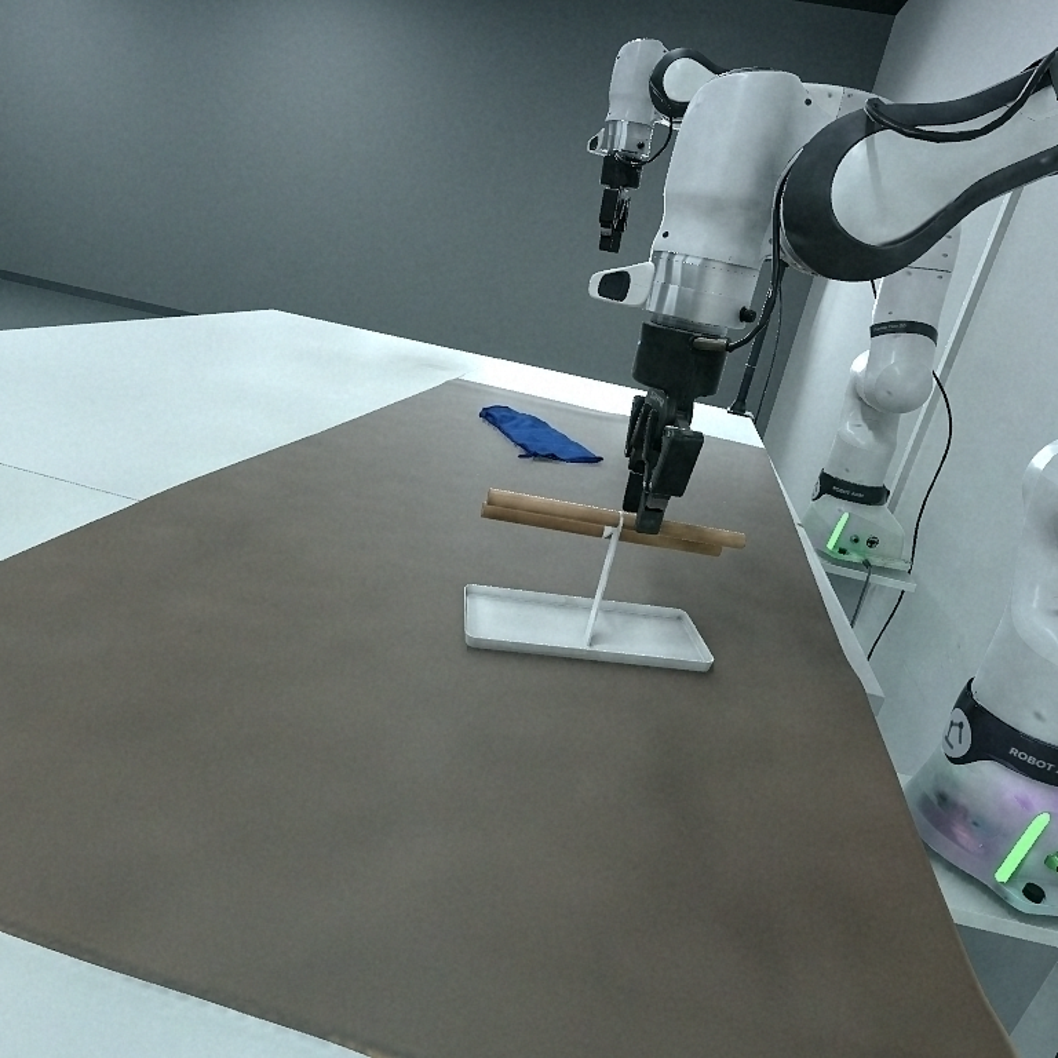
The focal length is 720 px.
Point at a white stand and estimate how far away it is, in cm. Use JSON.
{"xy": [630, 631], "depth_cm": 73.3}
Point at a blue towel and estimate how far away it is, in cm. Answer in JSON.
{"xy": [531, 433], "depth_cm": 144.1}
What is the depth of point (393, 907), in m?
0.397
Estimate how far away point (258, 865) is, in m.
0.407
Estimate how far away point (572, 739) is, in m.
0.561
